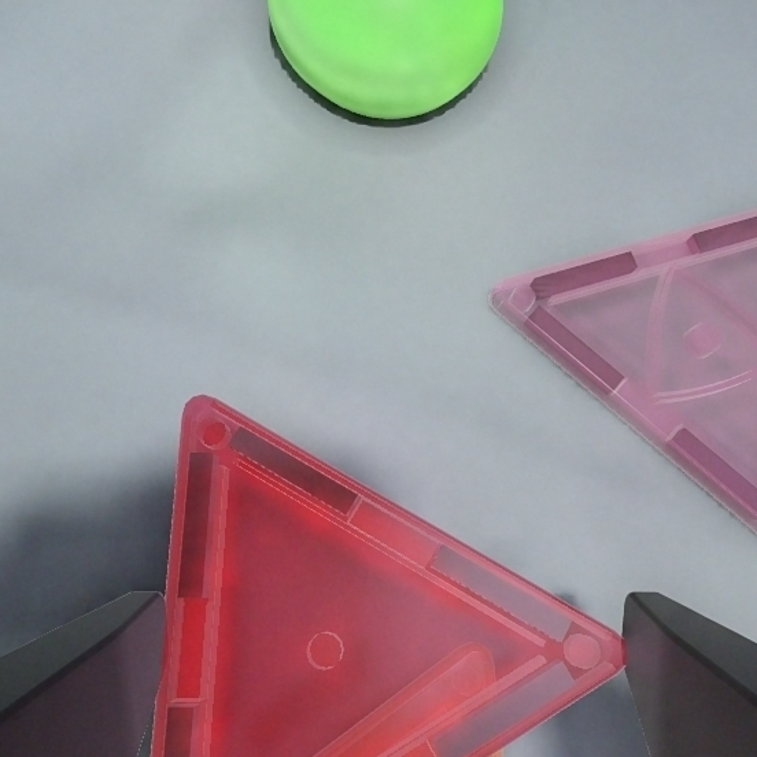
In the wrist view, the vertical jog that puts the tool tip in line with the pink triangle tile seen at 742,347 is 32 mm up.
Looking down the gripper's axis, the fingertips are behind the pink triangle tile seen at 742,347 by 43 mm.
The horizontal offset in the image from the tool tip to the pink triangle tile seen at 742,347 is 66 mm right.
